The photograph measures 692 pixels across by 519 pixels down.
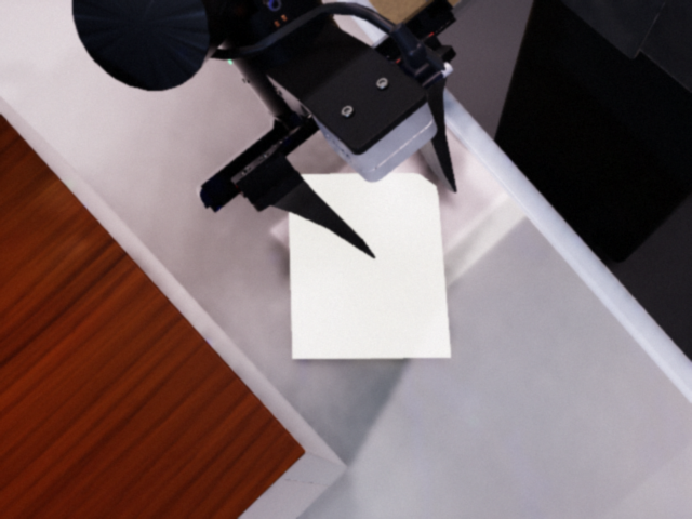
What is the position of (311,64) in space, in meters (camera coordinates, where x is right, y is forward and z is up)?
(-0.016, 0.379, 0.094)

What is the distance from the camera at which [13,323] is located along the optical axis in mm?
247

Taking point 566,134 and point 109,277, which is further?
point 566,134

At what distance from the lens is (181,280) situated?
470mm

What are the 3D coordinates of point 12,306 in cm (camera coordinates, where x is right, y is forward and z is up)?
(-10.5, 24.8, -1.5)

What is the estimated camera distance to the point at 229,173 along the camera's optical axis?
0.423 metres

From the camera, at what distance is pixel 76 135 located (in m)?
0.502

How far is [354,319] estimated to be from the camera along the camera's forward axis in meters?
0.455

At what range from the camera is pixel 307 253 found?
18.43 inches

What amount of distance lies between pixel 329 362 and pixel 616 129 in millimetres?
501

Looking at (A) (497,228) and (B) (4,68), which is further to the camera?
(B) (4,68)

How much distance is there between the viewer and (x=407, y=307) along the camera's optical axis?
455 millimetres

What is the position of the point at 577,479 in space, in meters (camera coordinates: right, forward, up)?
(0.125, 0.425, -0.119)

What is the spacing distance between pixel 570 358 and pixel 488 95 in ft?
2.460

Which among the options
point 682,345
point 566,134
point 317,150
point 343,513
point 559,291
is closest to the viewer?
point 343,513

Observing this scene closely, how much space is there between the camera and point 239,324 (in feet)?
1.511

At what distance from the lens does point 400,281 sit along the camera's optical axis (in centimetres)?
46.0

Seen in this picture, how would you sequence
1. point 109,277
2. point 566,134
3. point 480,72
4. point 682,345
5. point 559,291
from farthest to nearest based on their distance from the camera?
point 480,72
point 682,345
point 566,134
point 559,291
point 109,277

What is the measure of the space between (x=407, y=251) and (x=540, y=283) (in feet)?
0.260

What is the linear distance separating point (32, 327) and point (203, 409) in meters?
0.061

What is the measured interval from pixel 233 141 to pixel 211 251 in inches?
2.88

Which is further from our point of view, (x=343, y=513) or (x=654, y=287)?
(x=654, y=287)

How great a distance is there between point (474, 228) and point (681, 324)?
2.185 ft
